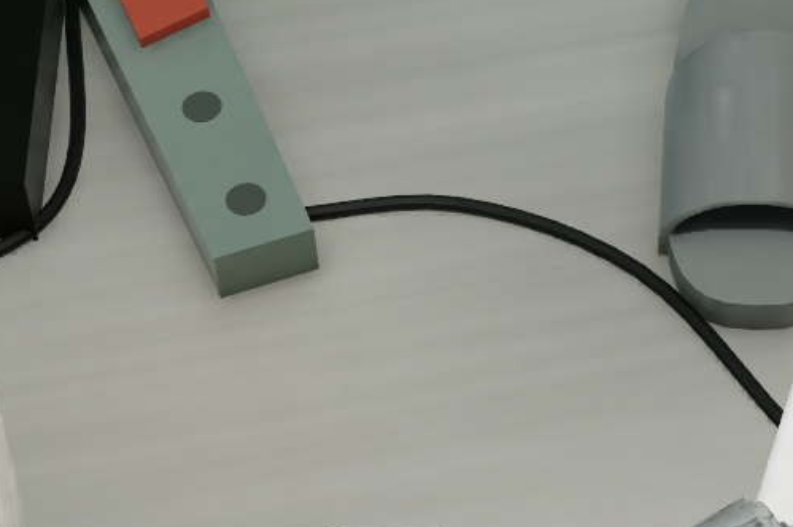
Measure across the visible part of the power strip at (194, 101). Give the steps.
True span ~ 6.7 cm
Endpoints: (138, 127), (246, 79)
Span in the image = sqrt((246 - 138)**2 + (127 - 79)**2) = 118 px
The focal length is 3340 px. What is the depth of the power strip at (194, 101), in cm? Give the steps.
Depth = focal length * true span / span in the image = 3340 * 6.7 / 118 = 189.6 cm
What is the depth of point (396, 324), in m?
1.785
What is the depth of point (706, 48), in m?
1.815
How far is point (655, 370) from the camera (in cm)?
176.2
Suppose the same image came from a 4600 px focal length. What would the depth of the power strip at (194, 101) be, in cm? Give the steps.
Depth = focal length * true span / span in the image = 4600 * 6.7 / 118 = 261.2 cm
